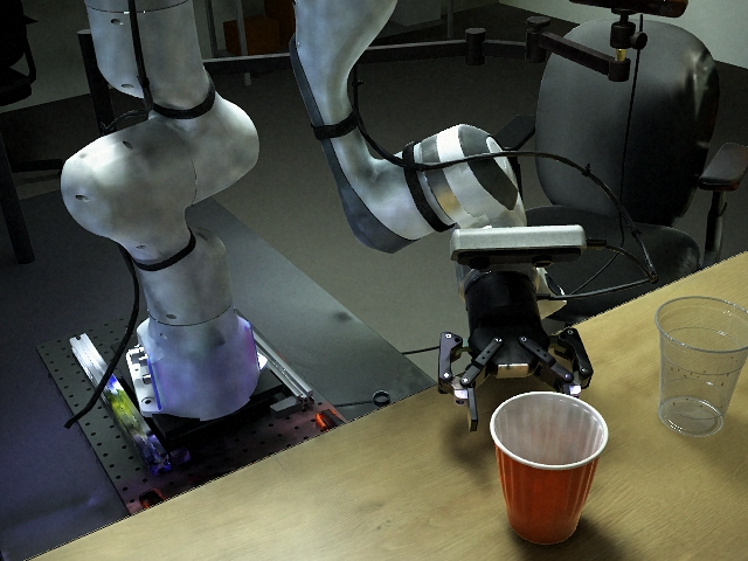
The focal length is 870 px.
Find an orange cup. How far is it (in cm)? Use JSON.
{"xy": [566, 451], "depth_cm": 80.4}
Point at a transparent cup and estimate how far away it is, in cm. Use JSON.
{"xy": [694, 351], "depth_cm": 82.5}
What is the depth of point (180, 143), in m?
0.99
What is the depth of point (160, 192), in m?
0.97
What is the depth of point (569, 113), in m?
2.17
